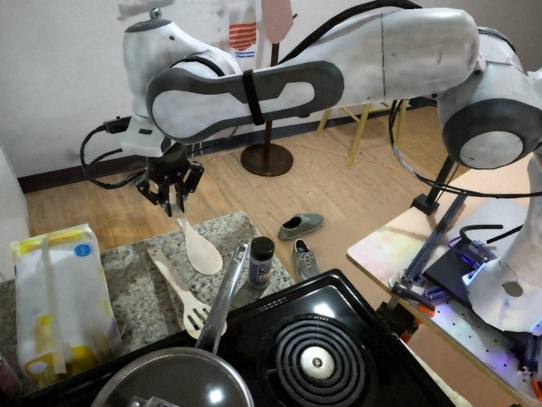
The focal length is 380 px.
the black capped shaker @ x=257, y=271 range from camera: 72 cm.
estimated depth of the grey shoe @ x=299, y=223: 207 cm.
viewer distance to point x=171, y=73: 47 cm.
the dark grey saucepan @ x=212, y=334 compared to the slotted wooden spoon @ x=164, y=260, nearer: The dark grey saucepan.
nearest to cam (point x=435, y=282|point x=192, y=243): Point x=192, y=243.
point x=410, y=215 ↔ the grey shoe @ x=299, y=223 distance: 96 cm.
nearer to lens (point x=483, y=281 / point x=350, y=217): Point x=483, y=281.
